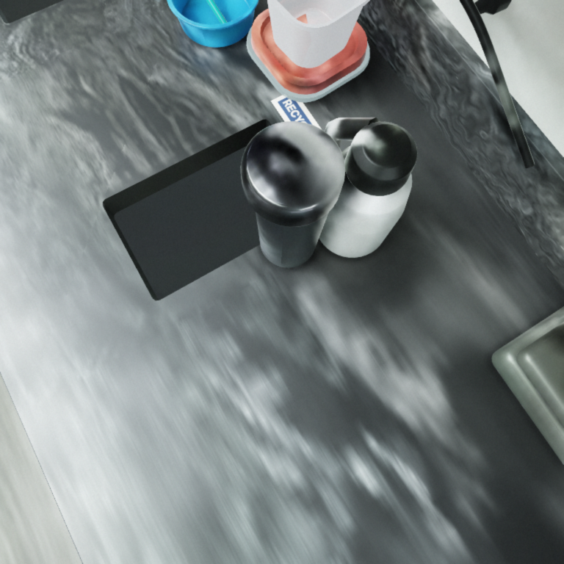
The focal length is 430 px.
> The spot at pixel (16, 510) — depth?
About 1222 mm
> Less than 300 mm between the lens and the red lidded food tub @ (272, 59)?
No
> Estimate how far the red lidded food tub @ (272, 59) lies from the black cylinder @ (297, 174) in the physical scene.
About 261 mm
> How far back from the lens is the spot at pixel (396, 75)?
About 578 mm
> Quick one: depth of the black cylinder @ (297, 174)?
About 325 mm
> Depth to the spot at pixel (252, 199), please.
About 337 mm
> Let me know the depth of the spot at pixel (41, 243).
About 508 mm
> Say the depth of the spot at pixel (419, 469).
About 454 mm
